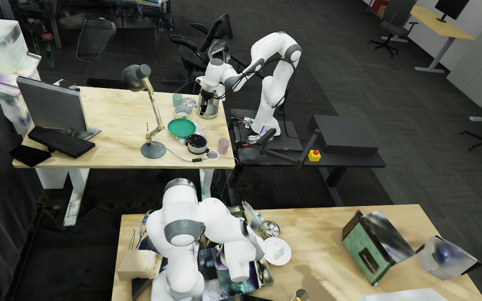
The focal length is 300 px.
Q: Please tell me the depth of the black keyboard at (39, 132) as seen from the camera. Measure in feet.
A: 5.3 feet
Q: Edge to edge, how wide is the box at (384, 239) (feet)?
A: 0.9 feet
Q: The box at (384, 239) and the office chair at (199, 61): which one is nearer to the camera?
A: the box
